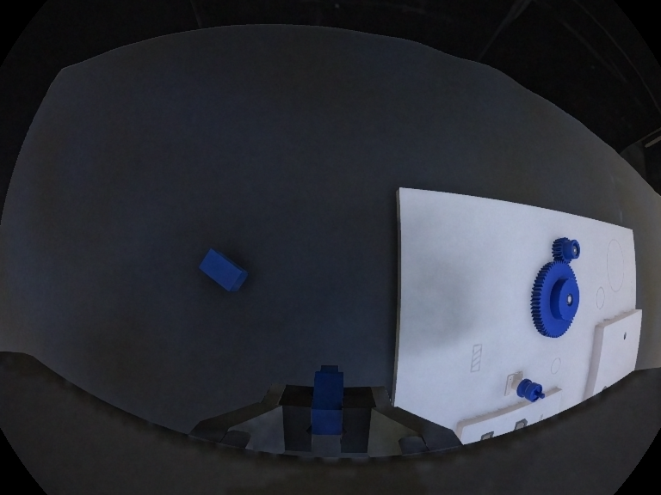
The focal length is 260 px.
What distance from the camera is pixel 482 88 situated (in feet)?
0.582

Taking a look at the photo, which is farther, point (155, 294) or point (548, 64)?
point (548, 64)

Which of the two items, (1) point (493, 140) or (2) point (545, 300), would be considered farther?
(1) point (493, 140)

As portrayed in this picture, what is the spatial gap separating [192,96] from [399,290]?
21.0 cm

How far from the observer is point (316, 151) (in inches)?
6.37

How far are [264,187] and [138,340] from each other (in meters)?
0.138

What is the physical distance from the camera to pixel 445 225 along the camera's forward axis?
0.155 metres

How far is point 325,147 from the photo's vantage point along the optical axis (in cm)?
16.3

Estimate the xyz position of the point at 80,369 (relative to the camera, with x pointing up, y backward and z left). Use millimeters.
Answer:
(-102, -126, 208)

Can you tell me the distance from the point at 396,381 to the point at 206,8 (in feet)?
2.494

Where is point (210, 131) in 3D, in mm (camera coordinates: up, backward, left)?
(83, -159, 86)

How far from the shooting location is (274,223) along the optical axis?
0.154 m

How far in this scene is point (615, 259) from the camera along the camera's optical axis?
171 mm

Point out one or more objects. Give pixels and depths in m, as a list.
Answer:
- blue stepped cylinder [522, 390]: 0.129 m
- blue block [327, 423]: 0.064 m
- large blue gear [546, 300]: 0.145 m

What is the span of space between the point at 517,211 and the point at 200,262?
0.228 metres

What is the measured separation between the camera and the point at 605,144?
0.668 ft

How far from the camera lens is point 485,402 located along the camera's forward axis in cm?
14.2

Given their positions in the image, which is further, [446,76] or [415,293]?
[446,76]
